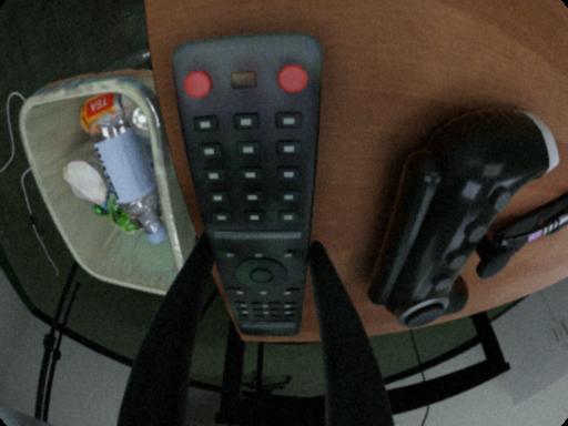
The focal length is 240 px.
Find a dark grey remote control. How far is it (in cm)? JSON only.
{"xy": [221, 85], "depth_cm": 6.1}
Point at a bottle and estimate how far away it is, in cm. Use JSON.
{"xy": [123, 141], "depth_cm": 23.0}
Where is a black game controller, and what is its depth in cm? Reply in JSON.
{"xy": [408, 270], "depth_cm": 11.2}
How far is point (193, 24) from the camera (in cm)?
6.5
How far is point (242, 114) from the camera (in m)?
0.065
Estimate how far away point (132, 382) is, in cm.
5.1
